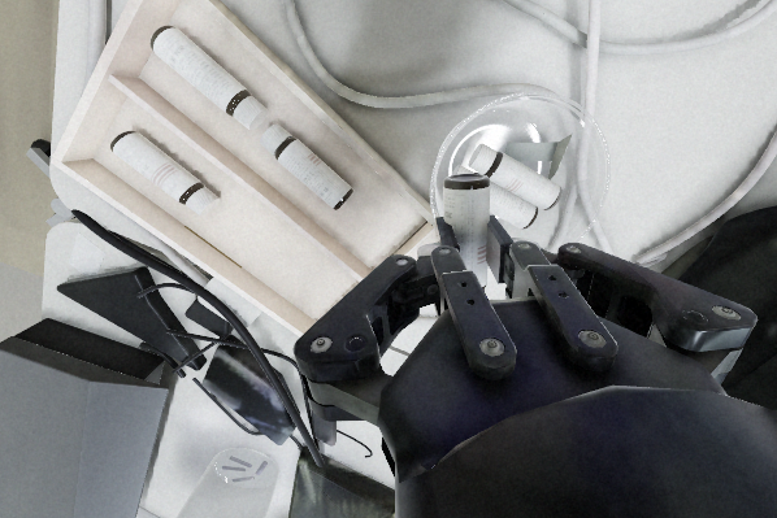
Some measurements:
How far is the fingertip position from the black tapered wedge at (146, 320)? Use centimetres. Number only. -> 33.9
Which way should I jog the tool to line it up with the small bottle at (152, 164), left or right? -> left
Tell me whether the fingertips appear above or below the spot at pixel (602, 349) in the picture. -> above
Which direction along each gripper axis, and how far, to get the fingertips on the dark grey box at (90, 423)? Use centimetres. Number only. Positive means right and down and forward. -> [-35.8, 23.5, 5.7]
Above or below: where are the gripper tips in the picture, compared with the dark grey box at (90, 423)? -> above
